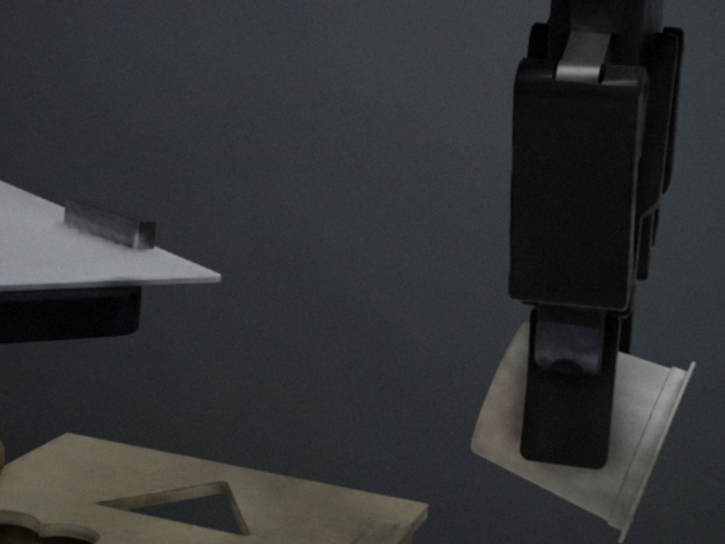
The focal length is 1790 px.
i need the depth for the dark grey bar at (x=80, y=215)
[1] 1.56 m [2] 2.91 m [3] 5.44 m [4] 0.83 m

4

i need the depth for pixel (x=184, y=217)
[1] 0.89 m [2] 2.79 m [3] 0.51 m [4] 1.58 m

4

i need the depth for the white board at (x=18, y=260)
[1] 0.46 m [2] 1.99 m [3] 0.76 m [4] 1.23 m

3

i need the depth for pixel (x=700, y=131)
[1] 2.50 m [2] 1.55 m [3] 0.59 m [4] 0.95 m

2

